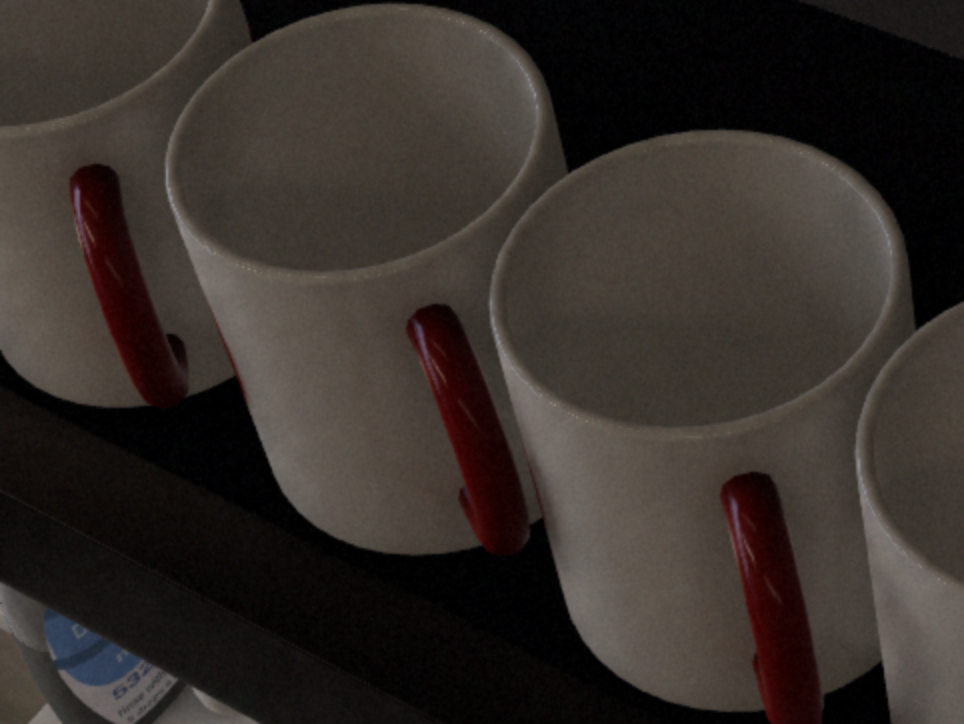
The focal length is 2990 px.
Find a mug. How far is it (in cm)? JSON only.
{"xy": [733, 589], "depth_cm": 59.5}
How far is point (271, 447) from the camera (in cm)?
66.5
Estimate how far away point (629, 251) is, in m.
0.63
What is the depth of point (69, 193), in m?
0.65
